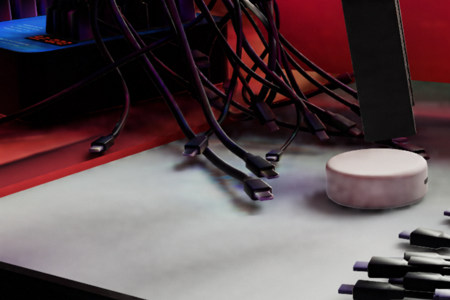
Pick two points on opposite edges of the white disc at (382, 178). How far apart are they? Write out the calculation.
True size ≈ 4.9 cm
Endpoints: (326, 178), (428, 178)
Size in the image = 428 - 326 = 102 px
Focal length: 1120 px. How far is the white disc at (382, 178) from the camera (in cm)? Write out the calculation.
Distance = focal length × true size / size in the image = 1120 × 4.9 / 102 = 53.8 cm
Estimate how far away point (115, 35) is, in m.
0.707
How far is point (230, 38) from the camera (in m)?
0.943
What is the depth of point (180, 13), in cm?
74.3
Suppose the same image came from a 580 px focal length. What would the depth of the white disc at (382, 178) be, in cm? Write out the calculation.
Distance = focal length × true size / size in the image = 580 × 4.9 / 102 = 27.9 cm
